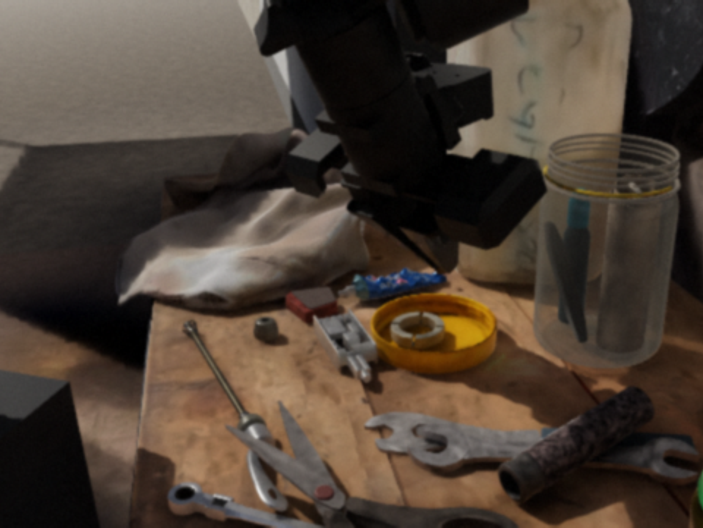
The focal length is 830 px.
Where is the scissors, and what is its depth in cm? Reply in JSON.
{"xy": [303, 475], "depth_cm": 43.8}
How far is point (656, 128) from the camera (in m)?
0.86
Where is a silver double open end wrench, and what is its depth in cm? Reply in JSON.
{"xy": [456, 456], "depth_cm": 47.7}
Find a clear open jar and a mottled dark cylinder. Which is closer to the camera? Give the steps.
Clear open jar: pixel (620, 241), depth ≈ 53.0 cm
Mottled dark cylinder: pixel (577, 442), depth ≈ 45.5 cm
Depths: 45.5 < 53.0
Answer: mottled dark cylinder
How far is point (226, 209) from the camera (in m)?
0.83
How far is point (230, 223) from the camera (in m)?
0.78
